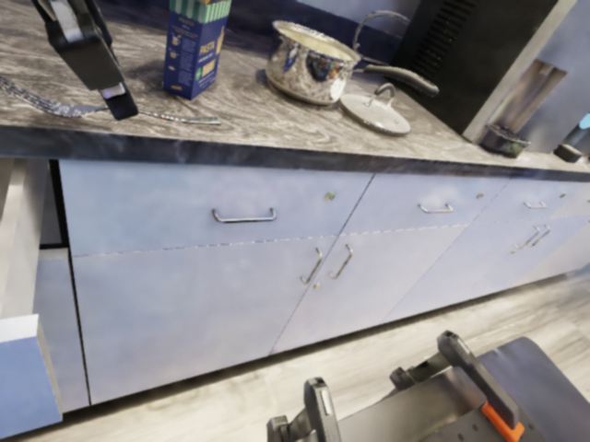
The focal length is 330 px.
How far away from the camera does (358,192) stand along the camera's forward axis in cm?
63.6

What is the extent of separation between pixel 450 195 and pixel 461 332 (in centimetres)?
107.2

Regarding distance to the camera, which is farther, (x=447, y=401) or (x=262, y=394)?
(x=262, y=394)

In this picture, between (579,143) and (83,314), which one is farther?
(579,143)

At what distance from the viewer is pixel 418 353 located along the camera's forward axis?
1.397m

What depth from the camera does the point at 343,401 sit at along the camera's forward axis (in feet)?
3.717

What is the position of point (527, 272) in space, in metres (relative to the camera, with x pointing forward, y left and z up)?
(1.705, -1.208, -0.265)

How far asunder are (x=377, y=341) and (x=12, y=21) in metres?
1.414

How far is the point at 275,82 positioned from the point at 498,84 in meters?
0.518

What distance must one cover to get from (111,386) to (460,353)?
78.6 centimetres

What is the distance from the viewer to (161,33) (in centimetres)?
65.5

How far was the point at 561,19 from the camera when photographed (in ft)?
2.089

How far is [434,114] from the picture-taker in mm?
884

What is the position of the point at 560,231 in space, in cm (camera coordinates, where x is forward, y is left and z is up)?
(141.3, -114.3, -4.6)

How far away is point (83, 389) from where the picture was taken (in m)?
0.742

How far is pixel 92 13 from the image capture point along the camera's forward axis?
22.8 cm

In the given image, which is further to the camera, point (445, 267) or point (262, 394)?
point (445, 267)
